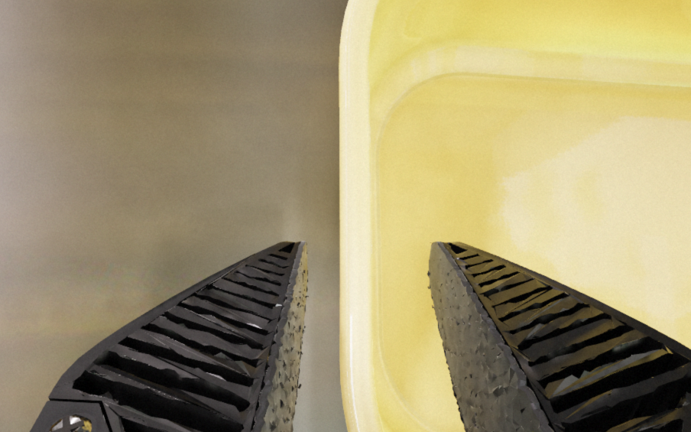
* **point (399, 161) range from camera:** 6.6 inches
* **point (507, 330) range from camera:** 2.8 inches
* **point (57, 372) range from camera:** 5.6 inches
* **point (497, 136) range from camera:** 6.9 inches
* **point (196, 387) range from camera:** 2.4 inches
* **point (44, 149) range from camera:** 6.0 inches
